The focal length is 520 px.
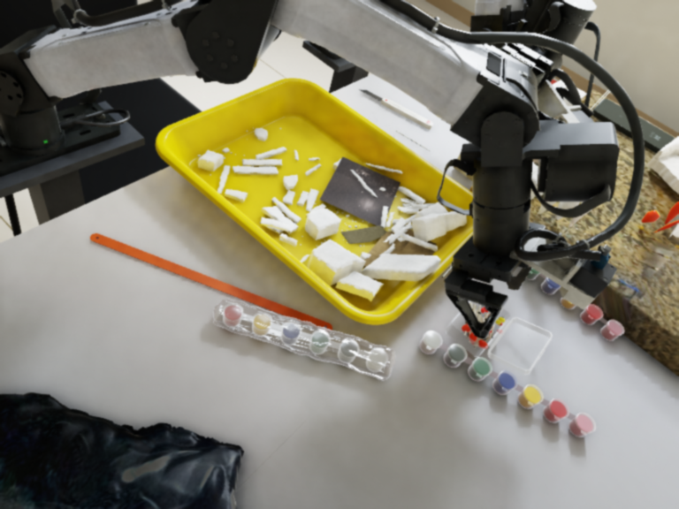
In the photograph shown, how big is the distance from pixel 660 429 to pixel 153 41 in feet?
2.303

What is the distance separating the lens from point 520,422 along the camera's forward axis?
0.579 m

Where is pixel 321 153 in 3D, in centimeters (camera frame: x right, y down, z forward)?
(-2.8, -15.6, 79.5)

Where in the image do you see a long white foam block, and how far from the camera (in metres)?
(406,262), 0.626 metres

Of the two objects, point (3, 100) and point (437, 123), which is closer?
point (3, 100)

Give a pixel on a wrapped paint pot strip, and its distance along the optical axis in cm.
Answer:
(320, 348), 55.5 cm

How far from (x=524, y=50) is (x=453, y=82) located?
0.270m

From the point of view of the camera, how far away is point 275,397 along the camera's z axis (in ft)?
1.748

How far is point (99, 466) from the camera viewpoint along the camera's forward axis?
44.1cm

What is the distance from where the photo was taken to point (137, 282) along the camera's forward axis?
0.581m

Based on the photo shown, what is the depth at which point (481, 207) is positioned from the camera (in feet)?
1.713

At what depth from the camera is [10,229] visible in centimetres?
152.0

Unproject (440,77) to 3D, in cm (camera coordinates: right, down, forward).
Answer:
(8.5, -14.8, 43.2)

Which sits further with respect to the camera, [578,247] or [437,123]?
[437,123]

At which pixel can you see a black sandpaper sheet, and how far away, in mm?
[354,192], 745 mm

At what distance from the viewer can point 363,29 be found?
0.423 metres

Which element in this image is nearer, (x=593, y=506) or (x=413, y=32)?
(x=413, y=32)

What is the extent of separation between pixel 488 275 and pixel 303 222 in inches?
10.53

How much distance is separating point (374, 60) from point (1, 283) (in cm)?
44.4

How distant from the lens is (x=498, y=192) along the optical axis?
0.500 m
